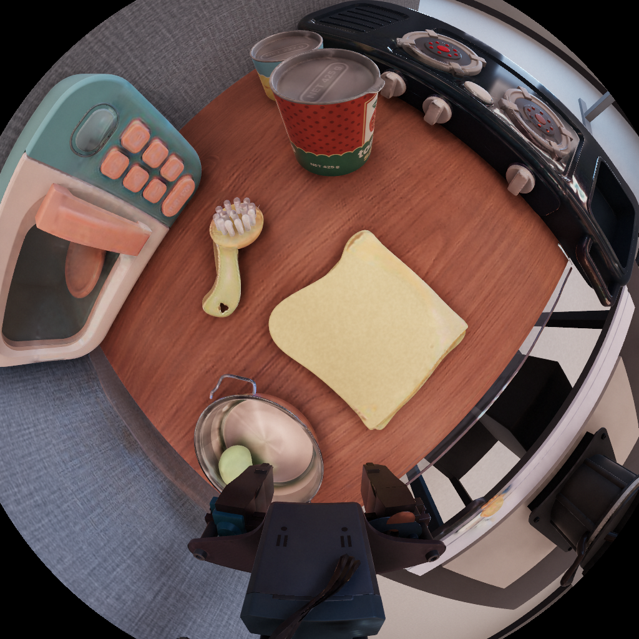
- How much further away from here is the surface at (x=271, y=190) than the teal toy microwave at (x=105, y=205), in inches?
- Seen from the camera, the surface at (x=271, y=190) lies further off than the teal toy microwave at (x=105, y=205) by about 2.6 inches.
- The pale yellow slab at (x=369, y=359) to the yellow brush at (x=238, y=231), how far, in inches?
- The pale yellow slab at (x=369, y=359) and the yellow brush at (x=238, y=231) are 4.9 inches apart.
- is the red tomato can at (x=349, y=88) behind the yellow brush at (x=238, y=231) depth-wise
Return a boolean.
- False
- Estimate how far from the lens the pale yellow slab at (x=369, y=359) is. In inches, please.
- From where the picture was taken, the pale yellow slab at (x=369, y=359) is about 6.6 inches away.
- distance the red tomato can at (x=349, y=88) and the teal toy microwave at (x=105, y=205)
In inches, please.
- The 3D distance between the red tomato can at (x=349, y=88) and the teal toy microwave at (x=105, y=205) comes to 6.8 inches.
